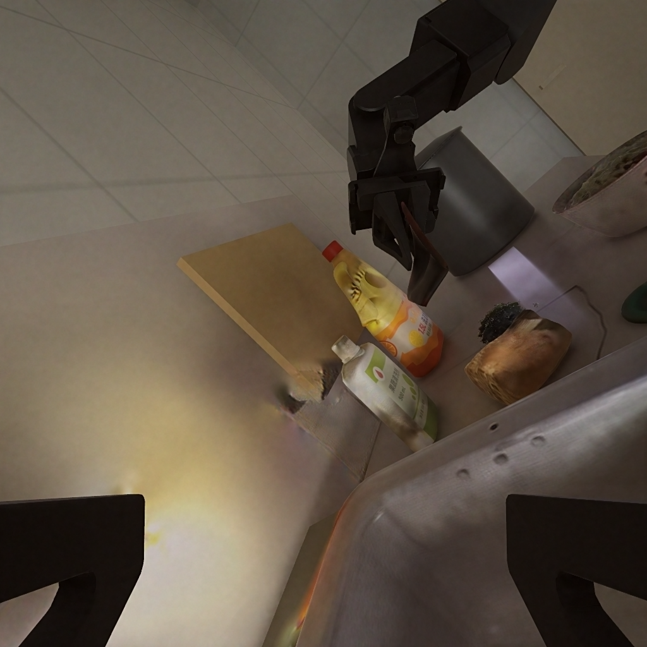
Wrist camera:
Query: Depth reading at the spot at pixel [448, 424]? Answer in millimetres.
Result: 442 millimeters
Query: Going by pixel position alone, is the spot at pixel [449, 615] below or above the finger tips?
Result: below
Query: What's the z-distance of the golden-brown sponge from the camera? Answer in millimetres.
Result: 347 millimeters
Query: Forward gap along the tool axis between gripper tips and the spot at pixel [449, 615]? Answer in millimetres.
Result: 242 millimeters
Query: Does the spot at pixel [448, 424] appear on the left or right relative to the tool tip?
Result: right
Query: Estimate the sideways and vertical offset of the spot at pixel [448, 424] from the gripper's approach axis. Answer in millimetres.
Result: 155 millimeters right; 70 millimeters down
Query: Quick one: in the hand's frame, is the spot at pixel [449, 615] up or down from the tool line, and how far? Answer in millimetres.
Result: 198 millimeters down
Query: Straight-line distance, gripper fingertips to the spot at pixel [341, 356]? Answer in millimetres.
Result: 392 millimeters
